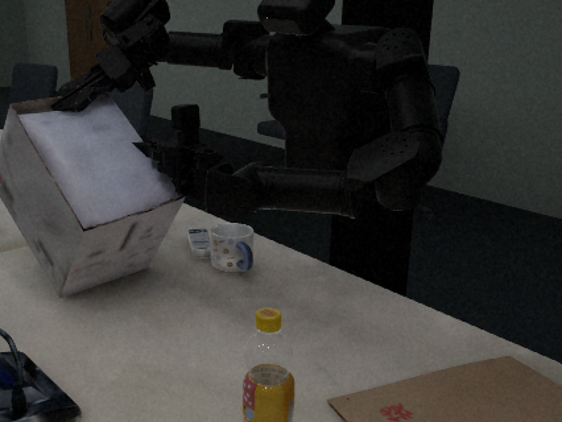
Question: Find the distance between the white cardboard box near (60, 235) and the white mug near (239, 241). Report lengths in m.
Answer: About 0.38 m.

Question: The white mug near (239, 241): how wide in m?
Answer: Something like 0.09 m.

Question: depth of the bottle near (275, 377)
Report lengths in m.
Answer: That's 0.71 m.

Question: Depth of the white mug near (239, 241) from the viewer in m?
Answer: Its depth is about 1.33 m.

Question: The white remote control near (201, 243) — depth in m?
Answer: Estimated at 1.46 m.

